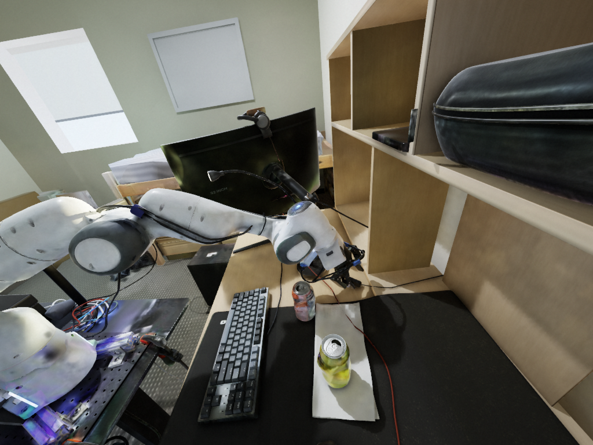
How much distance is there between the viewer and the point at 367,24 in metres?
0.537

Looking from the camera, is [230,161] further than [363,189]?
No

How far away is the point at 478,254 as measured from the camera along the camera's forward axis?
0.524 meters

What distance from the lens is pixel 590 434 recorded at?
1.285 feet

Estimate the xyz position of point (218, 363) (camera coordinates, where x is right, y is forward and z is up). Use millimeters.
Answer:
(-211, 553, -379)

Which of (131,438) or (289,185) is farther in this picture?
(131,438)

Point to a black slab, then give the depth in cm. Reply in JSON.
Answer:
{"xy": [385, 137], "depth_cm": 44.3}

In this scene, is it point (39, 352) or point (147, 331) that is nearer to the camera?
point (39, 352)

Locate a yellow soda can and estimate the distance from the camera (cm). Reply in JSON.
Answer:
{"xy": [336, 349], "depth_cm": 44.6}

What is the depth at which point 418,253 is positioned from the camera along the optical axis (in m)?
0.714

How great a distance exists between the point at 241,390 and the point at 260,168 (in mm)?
734

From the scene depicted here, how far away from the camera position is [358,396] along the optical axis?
45.7 centimetres

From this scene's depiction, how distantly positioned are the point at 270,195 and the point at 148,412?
2.941 feet

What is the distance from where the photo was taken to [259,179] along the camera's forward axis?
884 mm

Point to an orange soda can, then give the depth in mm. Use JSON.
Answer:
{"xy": [305, 309], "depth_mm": 619}

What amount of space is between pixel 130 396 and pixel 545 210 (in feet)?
2.984

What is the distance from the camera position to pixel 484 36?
27.5 centimetres

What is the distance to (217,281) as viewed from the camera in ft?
5.144

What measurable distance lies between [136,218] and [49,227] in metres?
0.140

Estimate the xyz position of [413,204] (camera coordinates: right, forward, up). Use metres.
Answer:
(0.353, 0.619, 0.055)

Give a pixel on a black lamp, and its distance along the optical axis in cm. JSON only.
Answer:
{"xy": [218, 174], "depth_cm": 63.3}
